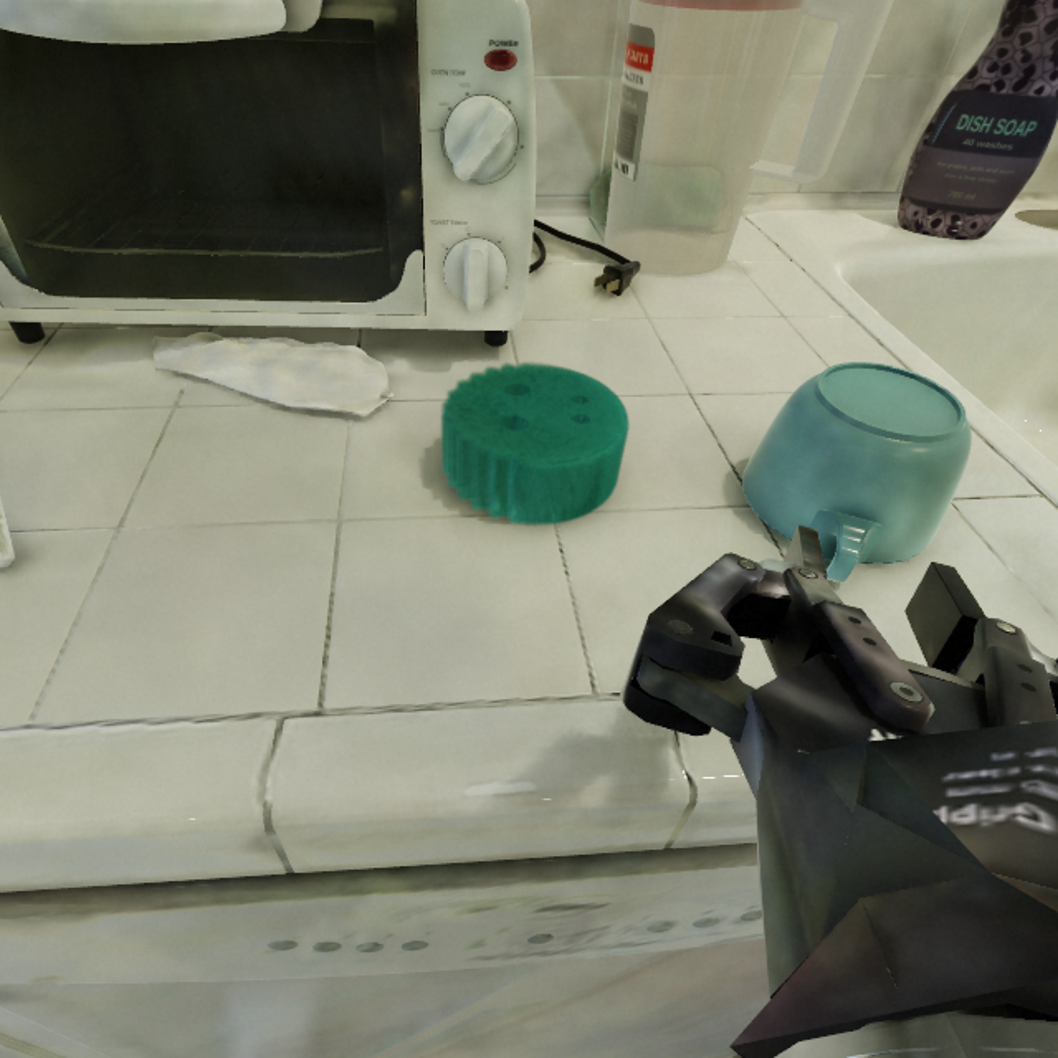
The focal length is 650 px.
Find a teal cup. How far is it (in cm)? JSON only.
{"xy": [867, 500], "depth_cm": 30.3}
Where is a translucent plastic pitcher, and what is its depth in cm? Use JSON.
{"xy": [705, 52], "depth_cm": 46.1}
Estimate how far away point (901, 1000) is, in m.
0.085
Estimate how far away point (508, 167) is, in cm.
37.5
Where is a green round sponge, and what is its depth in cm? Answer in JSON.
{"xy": [521, 471], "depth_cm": 31.3}
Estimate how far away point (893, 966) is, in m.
0.088
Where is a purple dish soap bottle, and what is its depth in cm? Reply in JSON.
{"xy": [971, 121], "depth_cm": 58.5}
